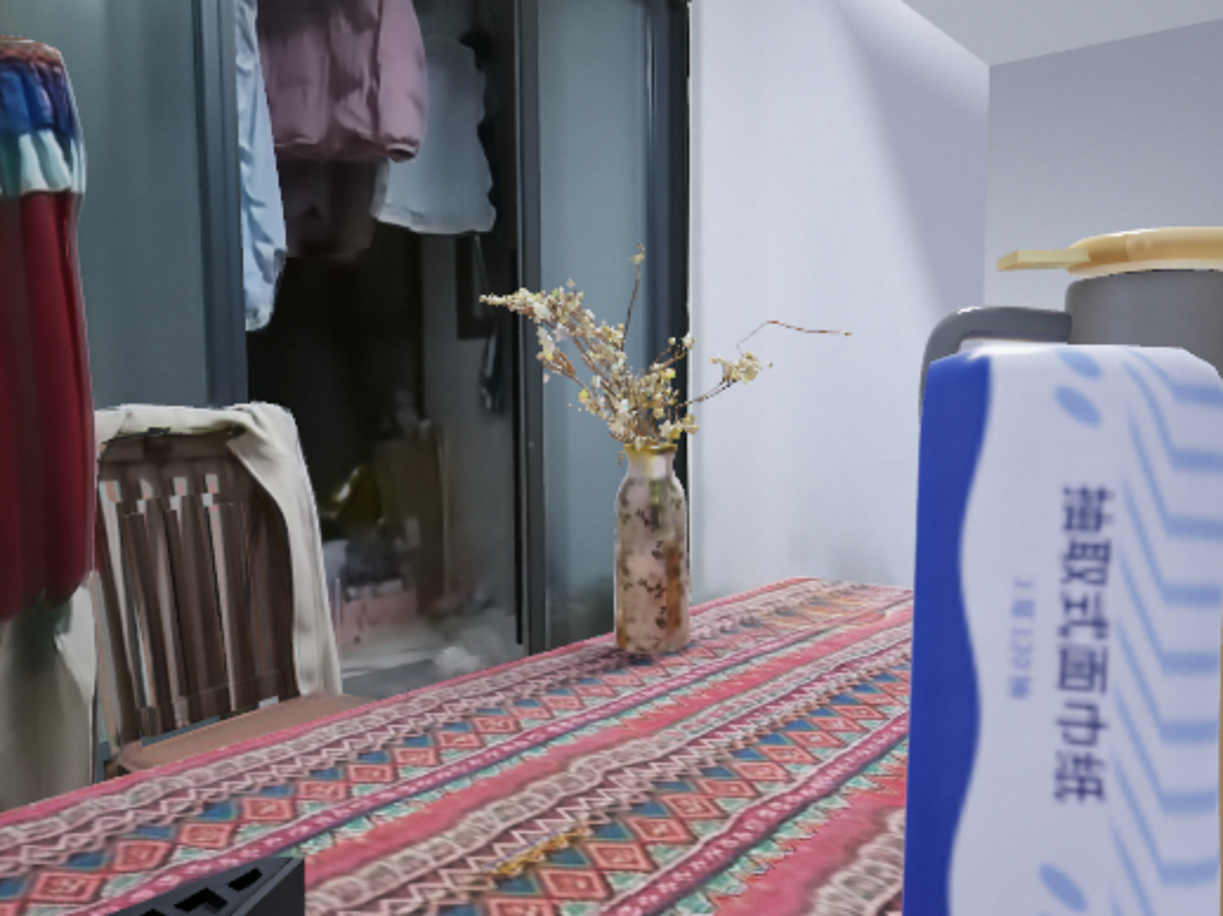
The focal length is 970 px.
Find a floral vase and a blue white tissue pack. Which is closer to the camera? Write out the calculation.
Floral vase: at (641, 558), depth ≈ 87.4 cm
Blue white tissue pack: at (1028, 728), depth ≈ 23.9 cm
Comparison: 23.9 < 87.4
Closer: blue white tissue pack
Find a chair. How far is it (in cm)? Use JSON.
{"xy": [131, 463], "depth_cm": 144.9}
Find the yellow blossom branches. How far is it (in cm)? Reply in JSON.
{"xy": [534, 305], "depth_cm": 83.1}
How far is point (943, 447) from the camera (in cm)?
24.9
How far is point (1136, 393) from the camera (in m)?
0.239
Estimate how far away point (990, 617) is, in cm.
24.2
